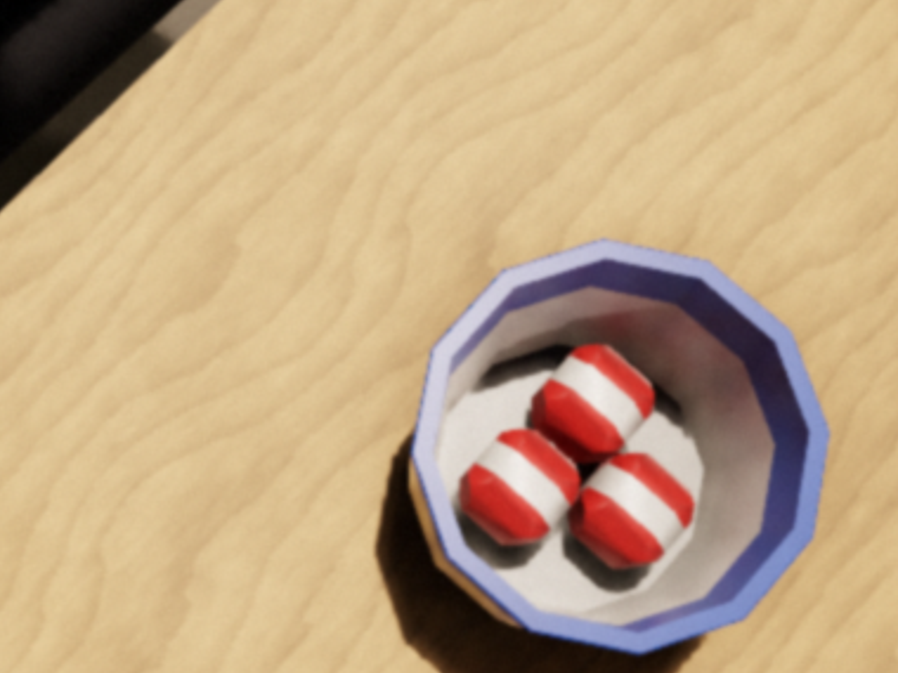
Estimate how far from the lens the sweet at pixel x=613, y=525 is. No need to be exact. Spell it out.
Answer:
Seventeen centimetres.
